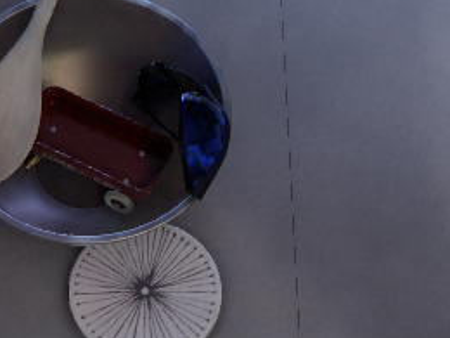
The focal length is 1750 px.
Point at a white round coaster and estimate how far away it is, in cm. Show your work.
Pixel: (165, 273)
Edge pixels: (72, 320), (219, 278)
Size in the image = √((219 − 72)² + (320 − 278)²) = 153 px
True size ≈ 10.4 cm
Depth = focal length × true size ÷ size in the image = 1750 × 10.4 ÷ 153 = 119.0 cm
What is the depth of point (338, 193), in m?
1.25
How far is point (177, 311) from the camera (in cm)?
118.4
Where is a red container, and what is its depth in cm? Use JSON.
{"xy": [78, 137], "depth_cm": 122.2}
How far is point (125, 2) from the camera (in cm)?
123.1
